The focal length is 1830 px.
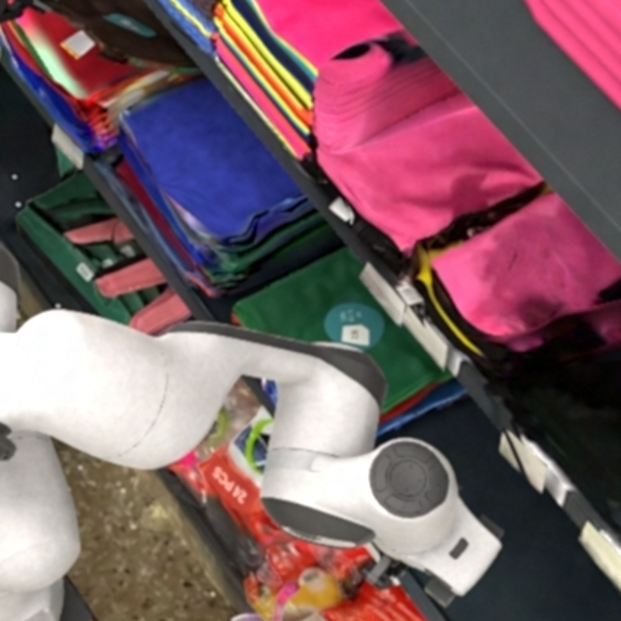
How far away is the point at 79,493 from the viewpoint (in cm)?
275.6

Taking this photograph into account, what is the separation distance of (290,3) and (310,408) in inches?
18.95

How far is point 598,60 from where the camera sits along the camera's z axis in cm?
163.3

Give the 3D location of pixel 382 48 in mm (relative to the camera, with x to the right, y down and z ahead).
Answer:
(75, -274, 1911)

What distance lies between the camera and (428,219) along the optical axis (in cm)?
194.5

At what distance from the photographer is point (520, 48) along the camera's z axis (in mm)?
1675

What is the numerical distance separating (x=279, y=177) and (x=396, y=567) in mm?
589

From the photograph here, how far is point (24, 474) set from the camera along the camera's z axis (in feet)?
5.746

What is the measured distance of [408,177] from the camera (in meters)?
1.992

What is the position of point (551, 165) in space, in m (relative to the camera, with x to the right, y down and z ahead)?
(0.211, -0.128, 1.623)

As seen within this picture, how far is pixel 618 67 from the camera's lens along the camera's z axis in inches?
63.72

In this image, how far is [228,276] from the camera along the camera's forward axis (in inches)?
90.66

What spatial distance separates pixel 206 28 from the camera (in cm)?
205.5

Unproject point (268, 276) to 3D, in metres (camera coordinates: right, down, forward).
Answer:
(-0.055, -0.043, 2.359)
